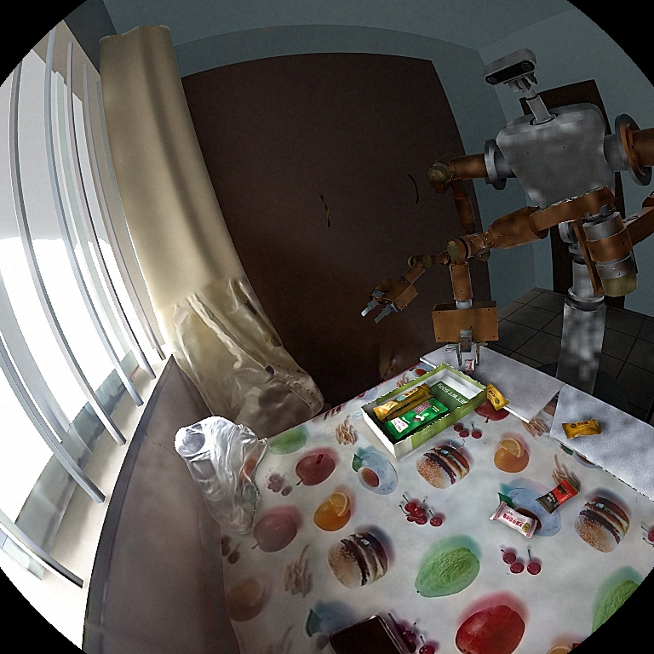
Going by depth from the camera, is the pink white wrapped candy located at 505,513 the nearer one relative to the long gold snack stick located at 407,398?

yes

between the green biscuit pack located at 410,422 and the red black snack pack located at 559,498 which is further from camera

Depth comparison of the green biscuit pack located at 410,422 and the red black snack pack located at 559,498: the farther is the green biscuit pack.

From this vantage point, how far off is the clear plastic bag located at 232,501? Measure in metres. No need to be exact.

By my estimate, the clear plastic bag located at 232,501 is 0.42 meters from the camera.

